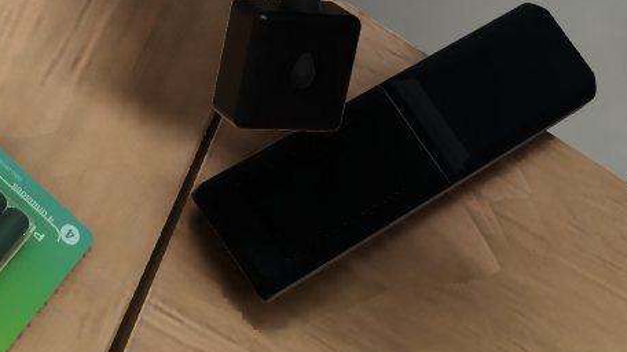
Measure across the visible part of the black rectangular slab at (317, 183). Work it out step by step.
True span ≈ 3.2 cm
Edge pixels: (298, 151), (343, 225)
Span in the image = √((343 − 298)² + (225 − 151)²) = 87 px
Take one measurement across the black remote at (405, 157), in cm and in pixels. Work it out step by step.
True span ≈ 4.9 cm
Edge pixels: (365, 91), (432, 200)
Span in the image = √((432 − 365)² + (200 − 91)²) = 128 px
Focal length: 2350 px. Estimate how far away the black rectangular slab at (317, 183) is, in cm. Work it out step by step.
Depth = focal length × true span / span in the image = 2350 × 3.2 / 87 = 86.4 cm
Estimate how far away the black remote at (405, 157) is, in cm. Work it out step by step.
Depth = focal length × true span / span in the image = 2350 × 4.9 / 128 = 90.0 cm
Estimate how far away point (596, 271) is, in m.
0.93
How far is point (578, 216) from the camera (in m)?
0.94
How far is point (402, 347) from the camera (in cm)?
87.2
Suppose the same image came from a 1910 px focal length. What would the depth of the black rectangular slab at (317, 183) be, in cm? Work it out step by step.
Depth = focal length × true span / span in the image = 1910 × 3.2 / 87 = 70.3 cm
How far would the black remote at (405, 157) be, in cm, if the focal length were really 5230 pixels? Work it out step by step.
Depth = focal length × true span / span in the image = 5230 × 4.9 / 128 = 200.2 cm
